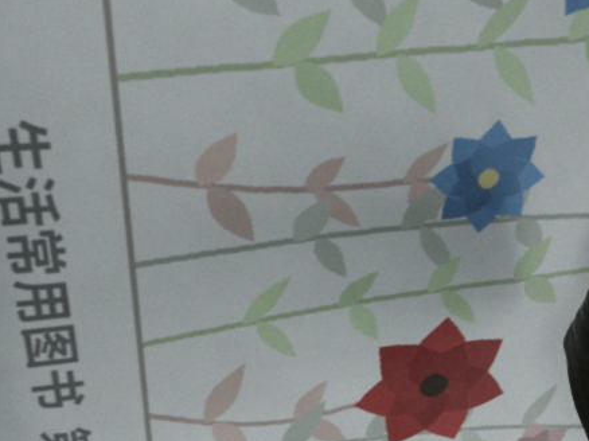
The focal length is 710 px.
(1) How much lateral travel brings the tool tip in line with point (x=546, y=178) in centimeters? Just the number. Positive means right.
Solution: 4.7
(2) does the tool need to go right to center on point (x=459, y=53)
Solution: yes
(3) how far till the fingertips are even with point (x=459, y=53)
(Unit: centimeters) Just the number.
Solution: 1.7
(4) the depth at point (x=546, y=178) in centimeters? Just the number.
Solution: 10.8
